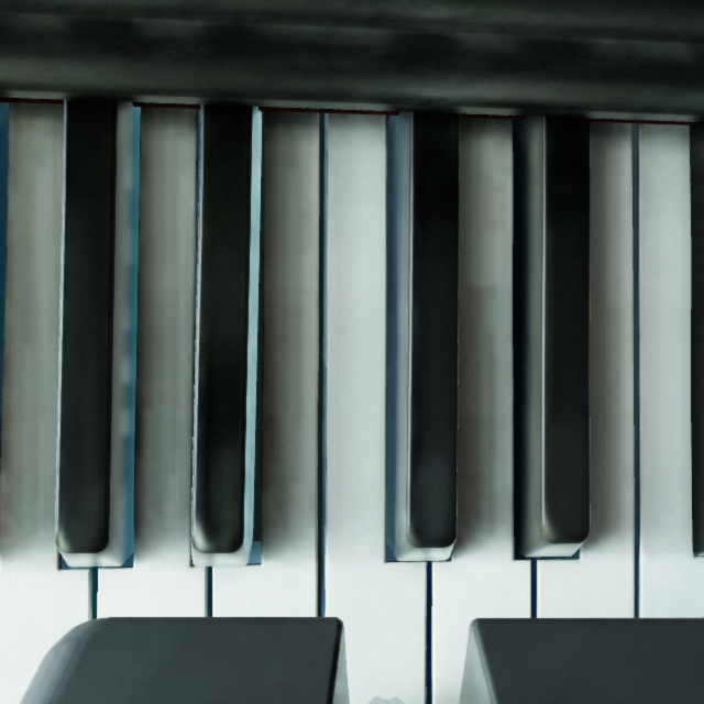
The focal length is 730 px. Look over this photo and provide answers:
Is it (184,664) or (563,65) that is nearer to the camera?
(184,664)

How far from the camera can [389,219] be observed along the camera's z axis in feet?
0.56

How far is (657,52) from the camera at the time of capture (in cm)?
13.3

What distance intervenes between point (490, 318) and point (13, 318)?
102mm

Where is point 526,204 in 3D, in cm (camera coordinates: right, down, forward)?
(3.8, -3.3, 16.0)

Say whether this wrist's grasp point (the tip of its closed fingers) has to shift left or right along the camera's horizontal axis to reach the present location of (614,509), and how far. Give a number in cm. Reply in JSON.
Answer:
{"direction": "right", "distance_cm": 5.2}

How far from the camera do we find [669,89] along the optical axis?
0.14 meters

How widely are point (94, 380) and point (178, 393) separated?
0.02 meters

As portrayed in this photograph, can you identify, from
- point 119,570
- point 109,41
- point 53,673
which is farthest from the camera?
point 119,570

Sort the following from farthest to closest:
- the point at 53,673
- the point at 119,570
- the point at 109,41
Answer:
1. the point at 119,570
2. the point at 109,41
3. the point at 53,673

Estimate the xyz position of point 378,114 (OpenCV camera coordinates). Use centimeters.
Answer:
(0.6, -5.2, 16.0)

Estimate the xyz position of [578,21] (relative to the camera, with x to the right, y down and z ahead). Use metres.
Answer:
(0.039, -0.057, 0.125)

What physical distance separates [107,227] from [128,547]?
0.221 feet

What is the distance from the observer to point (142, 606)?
0.15 metres

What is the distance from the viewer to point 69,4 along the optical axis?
4.66 inches

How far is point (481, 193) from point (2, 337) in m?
0.11

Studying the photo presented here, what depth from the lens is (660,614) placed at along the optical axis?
6.38 inches

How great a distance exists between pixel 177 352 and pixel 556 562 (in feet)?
0.31

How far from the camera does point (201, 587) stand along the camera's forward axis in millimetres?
154

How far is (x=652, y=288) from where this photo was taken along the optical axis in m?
0.16

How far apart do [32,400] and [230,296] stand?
0.05m

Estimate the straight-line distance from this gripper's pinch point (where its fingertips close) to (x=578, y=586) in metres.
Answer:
0.05

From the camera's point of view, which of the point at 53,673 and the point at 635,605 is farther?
the point at 635,605

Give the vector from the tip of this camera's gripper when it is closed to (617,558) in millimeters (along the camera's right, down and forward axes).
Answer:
(52, -29, 11)

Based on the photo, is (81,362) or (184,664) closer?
(184,664)

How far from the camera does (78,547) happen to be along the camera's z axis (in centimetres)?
14.0
